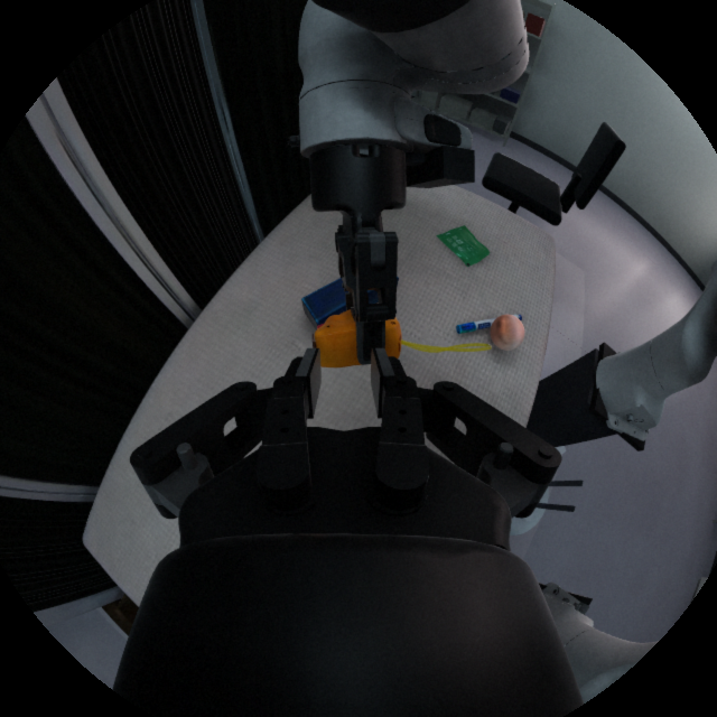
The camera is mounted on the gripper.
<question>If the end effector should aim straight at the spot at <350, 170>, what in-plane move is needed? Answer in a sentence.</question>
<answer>Relative to where the gripper currently aims, the spot at <350, 170> lies 0.1 in to the right and 4.6 in up.</answer>
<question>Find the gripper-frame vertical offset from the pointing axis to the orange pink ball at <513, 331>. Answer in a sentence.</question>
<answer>The up/down offset of the orange pink ball at <513, 331> from the tool axis, in the gripper's frame, is 2.1 in down.</answer>
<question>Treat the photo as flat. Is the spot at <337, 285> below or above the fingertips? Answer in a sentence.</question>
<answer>The spot at <337, 285> appears above the fingertips in the photo.</answer>
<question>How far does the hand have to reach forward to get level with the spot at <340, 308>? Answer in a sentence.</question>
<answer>Only counting the approach direction, the spot at <340, 308> is forward of the fingertip plane by 11.2 in.</answer>
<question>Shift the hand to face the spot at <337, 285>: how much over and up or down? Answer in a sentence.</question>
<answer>The lateral and vertical move bringing the gripper in line with the spot at <337, 285> is 0.6 in to the left and 0.0 in up.</answer>
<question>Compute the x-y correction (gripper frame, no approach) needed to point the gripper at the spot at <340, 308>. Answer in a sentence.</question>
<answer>To line the gripper up with the spot at <340, 308> in its own frame, it should move 0.5 in to the left and 1.2 in down.</answer>
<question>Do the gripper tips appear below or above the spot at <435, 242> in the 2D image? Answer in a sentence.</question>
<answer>In the 2D image, the gripper tips are below the spot at <435, 242>.</answer>
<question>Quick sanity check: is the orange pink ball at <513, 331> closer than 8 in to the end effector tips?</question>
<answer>no</answer>
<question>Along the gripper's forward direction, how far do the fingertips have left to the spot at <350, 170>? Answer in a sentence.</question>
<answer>The forward distance from the fingertips along the tool axis to the spot at <350, 170> is 2.3 in.</answer>
